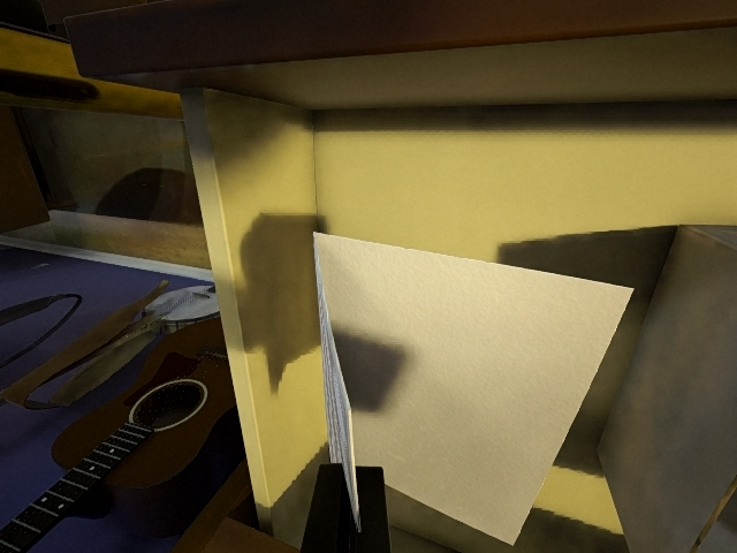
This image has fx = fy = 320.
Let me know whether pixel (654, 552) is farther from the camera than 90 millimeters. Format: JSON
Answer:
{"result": true}
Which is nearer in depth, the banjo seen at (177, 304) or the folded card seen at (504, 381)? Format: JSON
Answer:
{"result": "folded card"}
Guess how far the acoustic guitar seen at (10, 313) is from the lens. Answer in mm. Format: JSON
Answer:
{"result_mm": 1023}
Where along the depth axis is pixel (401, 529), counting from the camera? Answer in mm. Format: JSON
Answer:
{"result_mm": 297}
